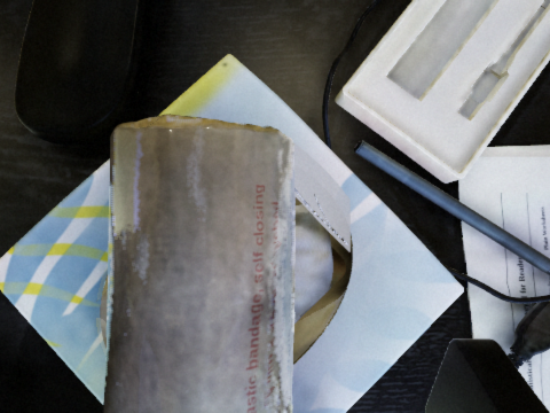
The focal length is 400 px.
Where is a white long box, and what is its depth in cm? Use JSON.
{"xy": [440, 70], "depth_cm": 26.7}
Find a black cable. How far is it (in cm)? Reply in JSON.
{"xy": [547, 297], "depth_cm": 24.0}
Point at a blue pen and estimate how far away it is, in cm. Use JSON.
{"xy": [417, 181], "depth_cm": 25.4}
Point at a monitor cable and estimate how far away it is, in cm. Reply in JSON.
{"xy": [529, 330], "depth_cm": 24.4}
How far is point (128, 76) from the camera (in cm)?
22.6
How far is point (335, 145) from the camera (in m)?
0.266
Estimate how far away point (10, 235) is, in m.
0.259
